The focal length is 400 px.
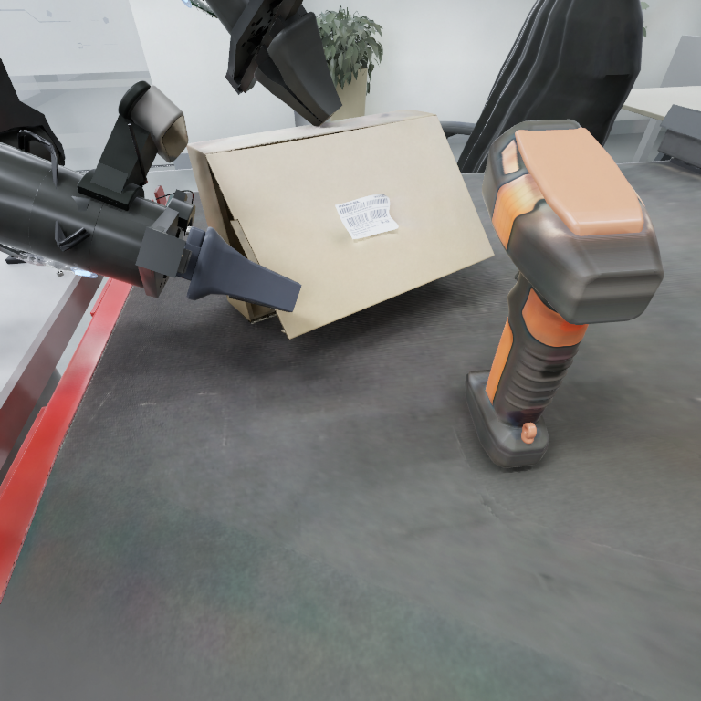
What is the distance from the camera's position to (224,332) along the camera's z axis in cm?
38.2

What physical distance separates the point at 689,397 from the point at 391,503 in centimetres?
25.6

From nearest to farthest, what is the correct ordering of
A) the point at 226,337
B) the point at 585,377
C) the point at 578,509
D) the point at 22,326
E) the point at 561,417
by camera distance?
the point at 578,509, the point at 561,417, the point at 585,377, the point at 226,337, the point at 22,326

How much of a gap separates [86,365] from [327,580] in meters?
0.284

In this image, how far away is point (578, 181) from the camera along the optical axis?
18.0 cm

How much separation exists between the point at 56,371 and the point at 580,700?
0.694 metres

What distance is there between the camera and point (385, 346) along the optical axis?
0.364 m

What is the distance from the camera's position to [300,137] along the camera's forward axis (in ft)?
1.084

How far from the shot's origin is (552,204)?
174 millimetres

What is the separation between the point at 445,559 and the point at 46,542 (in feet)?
0.768

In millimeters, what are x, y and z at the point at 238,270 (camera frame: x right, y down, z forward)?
(-69, -49, 246)

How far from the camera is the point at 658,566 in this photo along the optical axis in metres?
0.222

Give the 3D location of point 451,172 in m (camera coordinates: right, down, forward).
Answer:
(0.098, -0.173, 0.387)

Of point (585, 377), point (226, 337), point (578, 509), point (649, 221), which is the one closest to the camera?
point (649, 221)

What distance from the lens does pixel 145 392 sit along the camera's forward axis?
32.5 cm

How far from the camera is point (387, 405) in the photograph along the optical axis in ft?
1.022

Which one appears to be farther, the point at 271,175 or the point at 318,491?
the point at 271,175

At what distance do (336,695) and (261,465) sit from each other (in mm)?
132

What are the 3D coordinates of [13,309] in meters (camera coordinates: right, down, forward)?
(-0.418, -0.050, 0.495)

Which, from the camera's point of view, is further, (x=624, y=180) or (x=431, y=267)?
(x=431, y=267)

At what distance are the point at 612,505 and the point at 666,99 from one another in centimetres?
179.3

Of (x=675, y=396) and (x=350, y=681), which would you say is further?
(x=675, y=396)

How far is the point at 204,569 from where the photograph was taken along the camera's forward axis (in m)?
0.224
